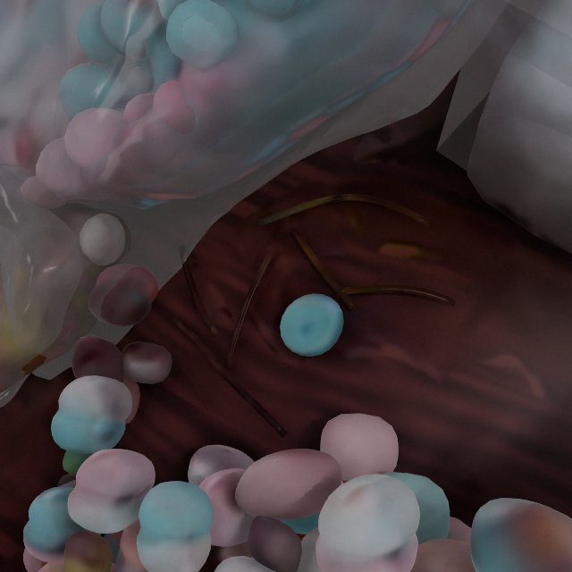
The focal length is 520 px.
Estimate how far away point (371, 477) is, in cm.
13.8
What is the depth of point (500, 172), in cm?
20.7
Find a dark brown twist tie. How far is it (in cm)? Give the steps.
Pixel: (188, 278)
Edge pixels: (184, 263), (214, 337)
Span in the image = sqrt((214 - 184)^2 + (337 - 263)^2) = 80 px
Real span ≈ 3.8 cm
Distance from the camera = focal length * real span / span in the image = 520 * 3.8 / 80 = 24.7 cm
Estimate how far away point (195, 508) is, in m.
0.15
